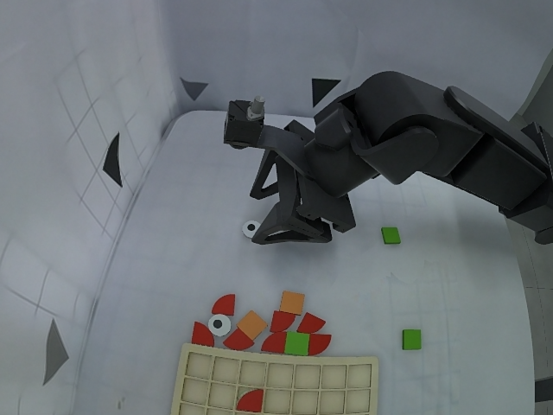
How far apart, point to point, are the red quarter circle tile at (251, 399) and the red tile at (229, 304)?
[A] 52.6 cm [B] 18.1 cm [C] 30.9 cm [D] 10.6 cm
[D]
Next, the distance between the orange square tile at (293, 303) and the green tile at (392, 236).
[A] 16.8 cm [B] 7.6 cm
[A]
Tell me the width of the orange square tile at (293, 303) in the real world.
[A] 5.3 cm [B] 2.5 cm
[B]
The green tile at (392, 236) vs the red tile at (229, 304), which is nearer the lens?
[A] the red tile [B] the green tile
[A]
